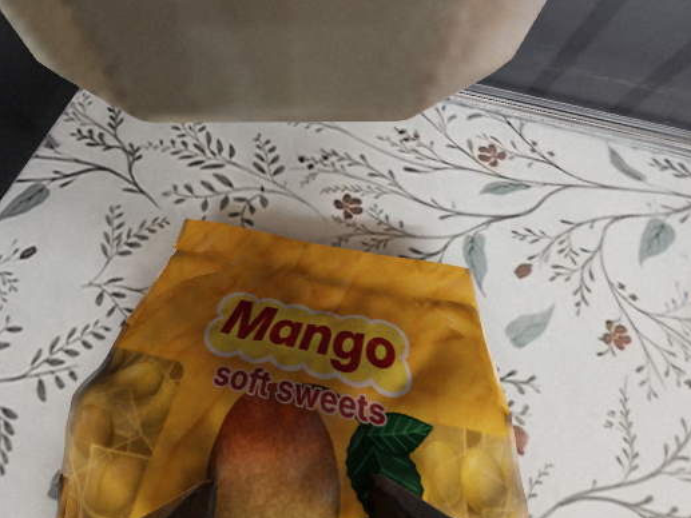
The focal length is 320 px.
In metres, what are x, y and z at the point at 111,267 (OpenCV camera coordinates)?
(-0.123, 0.004, 0.146)

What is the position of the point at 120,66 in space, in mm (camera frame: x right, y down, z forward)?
(-13, -11, 15)

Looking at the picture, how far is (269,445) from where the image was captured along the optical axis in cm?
8.6

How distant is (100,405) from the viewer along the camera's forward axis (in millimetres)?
83

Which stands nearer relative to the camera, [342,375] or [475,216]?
[342,375]

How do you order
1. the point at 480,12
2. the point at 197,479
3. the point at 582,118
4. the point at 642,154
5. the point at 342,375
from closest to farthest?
1. the point at 480,12
2. the point at 197,479
3. the point at 342,375
4. the point at 642,154
5. the point at 582,118

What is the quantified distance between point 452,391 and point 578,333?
104 millimetres

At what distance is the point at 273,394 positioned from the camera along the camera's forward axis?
9.3 centimetres

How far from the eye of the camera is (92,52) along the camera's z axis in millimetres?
15

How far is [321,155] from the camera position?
0.185 meters

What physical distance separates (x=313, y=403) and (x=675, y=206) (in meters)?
0.234

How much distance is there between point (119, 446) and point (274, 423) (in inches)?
1.68

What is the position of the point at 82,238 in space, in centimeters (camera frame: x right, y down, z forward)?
(-14.3, -1.1, 14.7)

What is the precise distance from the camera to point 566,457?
158 mm

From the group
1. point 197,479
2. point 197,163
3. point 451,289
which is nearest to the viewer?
point 197,479

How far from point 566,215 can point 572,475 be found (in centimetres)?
12.6

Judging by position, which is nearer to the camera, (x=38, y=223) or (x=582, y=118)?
(x=38, y=223)

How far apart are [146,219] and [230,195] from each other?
4.7 cm

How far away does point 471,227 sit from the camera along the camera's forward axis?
0.185 m

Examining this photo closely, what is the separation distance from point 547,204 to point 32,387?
0.277 m

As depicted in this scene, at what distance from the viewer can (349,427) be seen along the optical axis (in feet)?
0.308

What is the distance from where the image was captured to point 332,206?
0.176 meters

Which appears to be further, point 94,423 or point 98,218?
point 98,218
